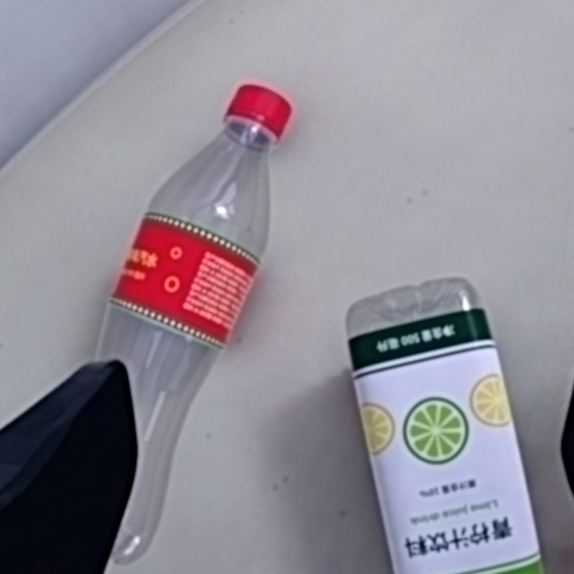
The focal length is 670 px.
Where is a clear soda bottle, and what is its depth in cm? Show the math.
Pixel: (177, 270)
Opposite edges: (106, 308), (222, 353)
Size in pixels = √((222 - 106)² + (353 - 308)²) = 124 px
Physical size ≈ 5.5 cm
Depth = focal length · physical size / size in pixels = 670 · 5.5 / 124 = 29.7 cm
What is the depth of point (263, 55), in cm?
36.2
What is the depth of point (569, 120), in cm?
32.4
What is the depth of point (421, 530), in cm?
23.6
